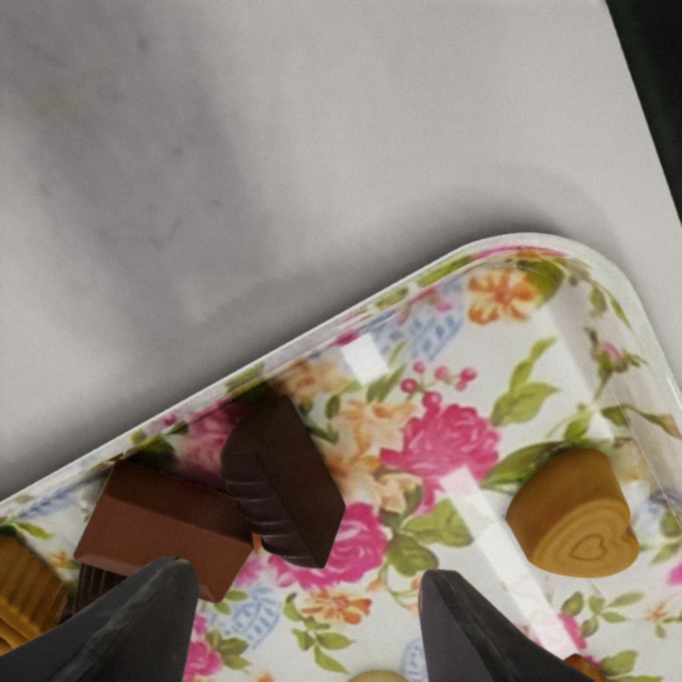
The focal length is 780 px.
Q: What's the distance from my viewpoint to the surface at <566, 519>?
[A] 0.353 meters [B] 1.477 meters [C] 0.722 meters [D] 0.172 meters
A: [D]
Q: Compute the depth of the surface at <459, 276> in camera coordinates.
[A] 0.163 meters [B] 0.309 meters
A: [A]
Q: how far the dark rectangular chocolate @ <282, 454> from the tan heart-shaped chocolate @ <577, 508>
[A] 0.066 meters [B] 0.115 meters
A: [A]
